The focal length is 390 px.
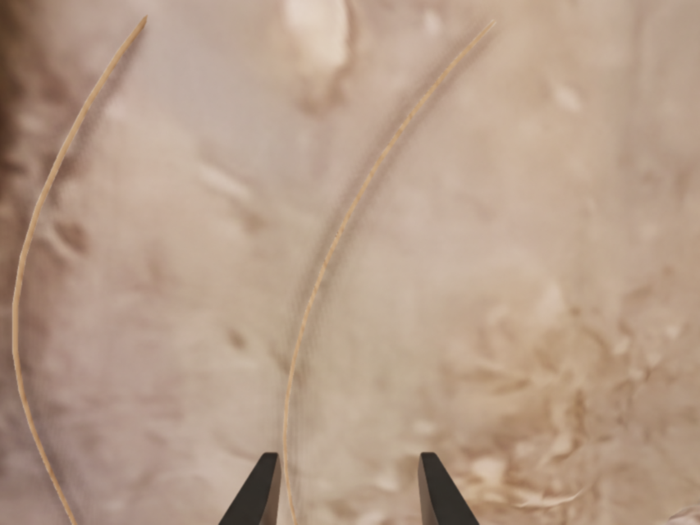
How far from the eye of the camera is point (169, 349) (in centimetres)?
20.1

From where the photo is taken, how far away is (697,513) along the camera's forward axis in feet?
0.735

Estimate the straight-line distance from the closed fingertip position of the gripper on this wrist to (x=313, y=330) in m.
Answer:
0.083

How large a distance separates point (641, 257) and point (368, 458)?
0.171 m

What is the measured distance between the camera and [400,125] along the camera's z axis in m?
0.160

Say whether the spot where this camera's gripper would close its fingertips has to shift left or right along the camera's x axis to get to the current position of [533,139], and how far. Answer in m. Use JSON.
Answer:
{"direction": "right", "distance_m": 0.080}

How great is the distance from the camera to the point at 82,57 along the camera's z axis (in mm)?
153

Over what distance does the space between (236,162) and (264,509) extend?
0.392 feet

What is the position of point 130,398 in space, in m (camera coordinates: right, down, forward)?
(-0.120, 0.075, 0.212)

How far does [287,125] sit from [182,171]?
0.047m

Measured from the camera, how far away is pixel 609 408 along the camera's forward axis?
0.203 m

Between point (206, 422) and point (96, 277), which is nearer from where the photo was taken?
point (96, 277)

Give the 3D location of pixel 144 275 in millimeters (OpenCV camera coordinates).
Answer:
(-94, 6, 177)

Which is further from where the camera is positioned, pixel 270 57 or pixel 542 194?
pixel 542 194

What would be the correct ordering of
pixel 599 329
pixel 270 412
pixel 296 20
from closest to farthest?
pixel 296 20, pixel 599 329, pixel 270 412

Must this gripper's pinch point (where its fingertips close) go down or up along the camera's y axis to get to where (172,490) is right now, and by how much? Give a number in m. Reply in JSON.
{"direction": "down", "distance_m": 0.087}

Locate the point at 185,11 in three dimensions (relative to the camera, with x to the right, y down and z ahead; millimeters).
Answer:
(-59, -90, 138)

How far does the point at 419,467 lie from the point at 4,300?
0.717 feet

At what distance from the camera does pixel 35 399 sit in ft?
0.677

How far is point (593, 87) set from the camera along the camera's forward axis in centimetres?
16.6

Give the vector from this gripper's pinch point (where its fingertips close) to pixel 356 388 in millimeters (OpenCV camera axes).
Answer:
(3, 7, 84)

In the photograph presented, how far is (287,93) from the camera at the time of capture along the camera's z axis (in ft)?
0.484

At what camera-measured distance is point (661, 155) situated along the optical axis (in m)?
0.176

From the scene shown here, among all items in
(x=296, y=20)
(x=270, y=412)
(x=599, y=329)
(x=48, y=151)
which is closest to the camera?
(x=296, y=20)

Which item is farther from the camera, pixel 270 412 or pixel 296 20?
pixel 270 412

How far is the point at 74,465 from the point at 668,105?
1.180 ft

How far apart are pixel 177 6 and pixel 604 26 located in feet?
0.552
